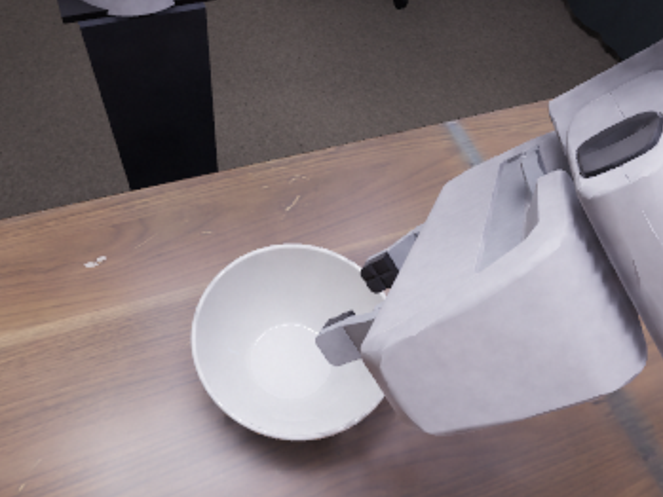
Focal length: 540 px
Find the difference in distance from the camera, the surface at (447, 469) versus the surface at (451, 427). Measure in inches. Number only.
8.9
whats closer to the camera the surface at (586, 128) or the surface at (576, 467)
surface at (586, 128)
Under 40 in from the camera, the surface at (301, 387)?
yes
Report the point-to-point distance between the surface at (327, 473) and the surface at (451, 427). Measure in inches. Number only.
9.5
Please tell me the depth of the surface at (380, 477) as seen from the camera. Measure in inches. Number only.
15.1
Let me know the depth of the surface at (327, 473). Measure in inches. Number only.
14.9
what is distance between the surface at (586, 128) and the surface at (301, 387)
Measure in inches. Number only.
11.0
